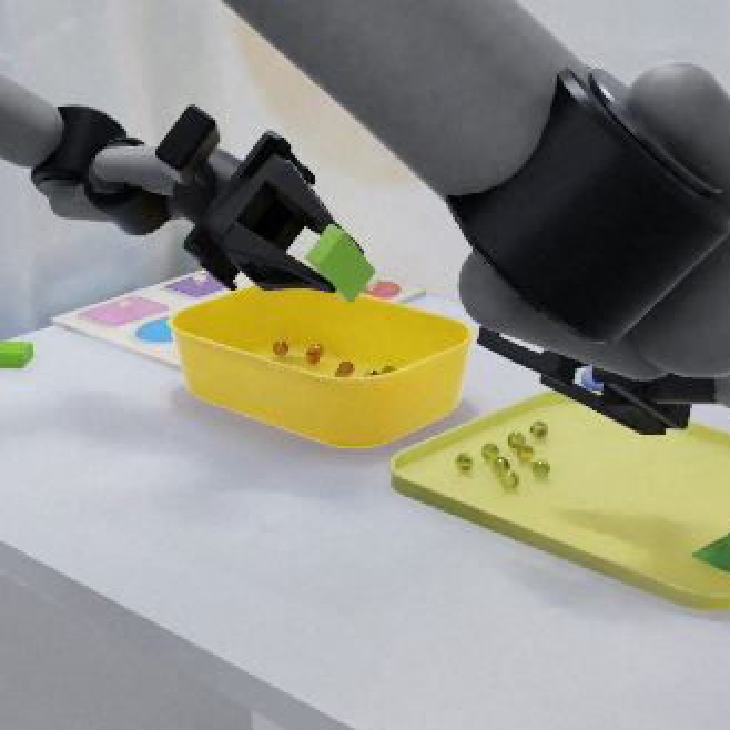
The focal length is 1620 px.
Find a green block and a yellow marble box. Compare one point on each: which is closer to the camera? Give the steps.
Green block: at (327, 258), depth ≈ 106.2 cm
Yellow marble box: at (216, 353), depth ≈ 123.3 cm
Comparison: 106.2 < 123.3
Closer to the camera: green block
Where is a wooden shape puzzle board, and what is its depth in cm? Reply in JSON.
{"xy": [76, 325], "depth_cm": 146.3}
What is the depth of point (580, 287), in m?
0.557
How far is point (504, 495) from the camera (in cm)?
109.6
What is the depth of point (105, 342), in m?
1.426
